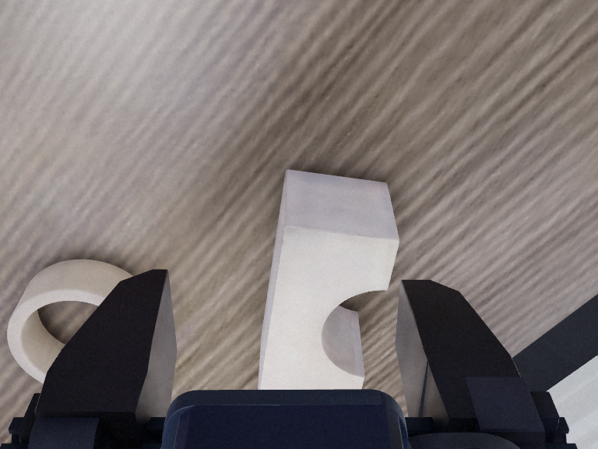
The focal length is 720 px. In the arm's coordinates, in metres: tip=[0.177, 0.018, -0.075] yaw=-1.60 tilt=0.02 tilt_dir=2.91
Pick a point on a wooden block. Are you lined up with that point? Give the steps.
Wooden block: at (324, 256)
Where the gripper would land: (288, 271)
Offset right in the image ≈ 0.009 m
Offset up in the image ≈ 0.004 m
Image right, in the arm's axes = (cos(yaw), sin(yaw)) = (cos(-1.60), sin(-1.60)) = (-0.029, -1.000)
Image up, in the arm's axes = (-sin(yaw), cos(yaw)) = (1.000, -0.029)
Move = offset right * image right + offset up * image up = 0.009 * (-0.029, -1.000) + 0.004 * (1.000, -0.029) = (0.004, -0.009) m
New position = tip + move = (0.177, 0.018) + (0.004, -0.009) = (0.181, 0.009) m
Distance to move = sqrt(0.004^2 + (-0.009)^2) = 0.010 m
Lined up (within 0.02 m)? 0.010 < 0.02, so yes
